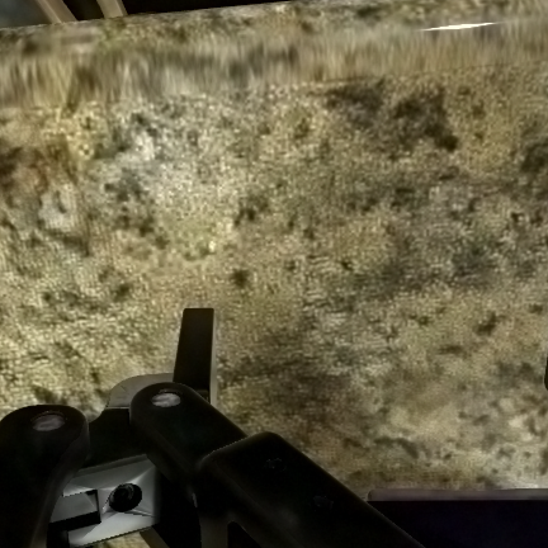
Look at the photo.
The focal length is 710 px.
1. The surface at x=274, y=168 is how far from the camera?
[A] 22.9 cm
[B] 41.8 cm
[A]
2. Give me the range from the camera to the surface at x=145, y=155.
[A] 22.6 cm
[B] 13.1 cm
[A]
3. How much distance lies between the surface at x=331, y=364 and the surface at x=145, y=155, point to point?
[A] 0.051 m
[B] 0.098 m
[B]
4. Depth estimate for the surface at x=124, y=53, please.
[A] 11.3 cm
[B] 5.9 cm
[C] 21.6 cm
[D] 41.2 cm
[C]
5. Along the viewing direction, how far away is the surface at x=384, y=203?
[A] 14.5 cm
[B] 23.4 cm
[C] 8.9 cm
[B]
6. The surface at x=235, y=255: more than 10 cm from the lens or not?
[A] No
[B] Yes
[B]
